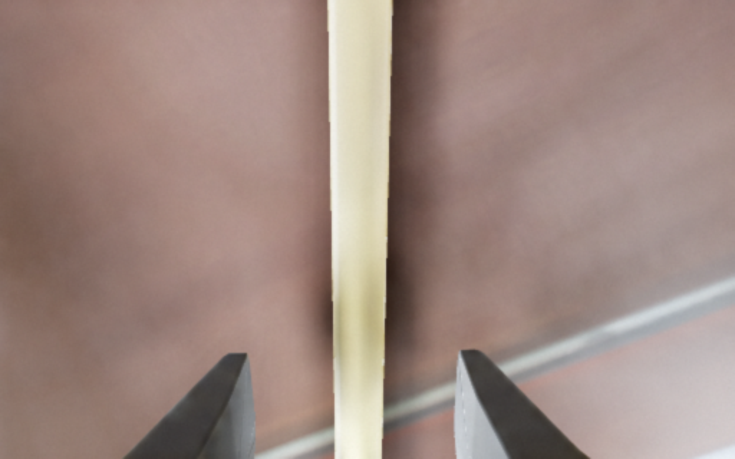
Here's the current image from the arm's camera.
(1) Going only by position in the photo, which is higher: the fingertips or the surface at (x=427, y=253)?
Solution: The surface at (x=427, y=253).
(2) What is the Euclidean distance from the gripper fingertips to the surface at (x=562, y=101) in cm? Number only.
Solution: 4.7
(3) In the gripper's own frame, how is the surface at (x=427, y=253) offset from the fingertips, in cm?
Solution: right 1.0 / up 1.7 / forward 0.6
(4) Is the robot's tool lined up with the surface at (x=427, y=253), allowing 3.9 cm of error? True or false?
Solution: True.
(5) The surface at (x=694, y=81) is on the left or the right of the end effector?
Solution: right
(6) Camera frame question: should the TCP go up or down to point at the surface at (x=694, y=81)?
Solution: up
